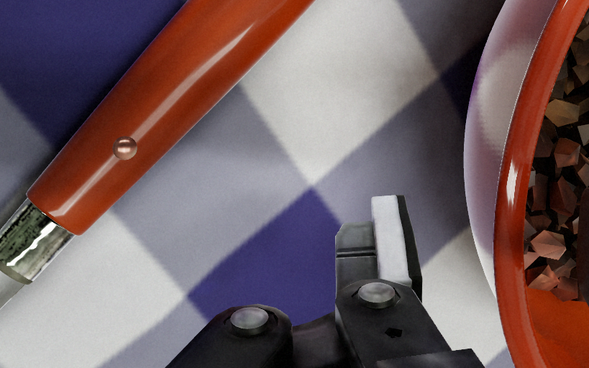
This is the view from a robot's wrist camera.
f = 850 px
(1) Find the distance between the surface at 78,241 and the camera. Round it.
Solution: 18 cm
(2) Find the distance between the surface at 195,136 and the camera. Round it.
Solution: 19 cm
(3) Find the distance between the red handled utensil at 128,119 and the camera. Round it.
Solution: 17 cm
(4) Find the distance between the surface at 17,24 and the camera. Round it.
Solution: 16 cm
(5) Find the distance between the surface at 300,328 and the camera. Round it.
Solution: 12 cm
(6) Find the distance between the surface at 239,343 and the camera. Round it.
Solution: 11 cm
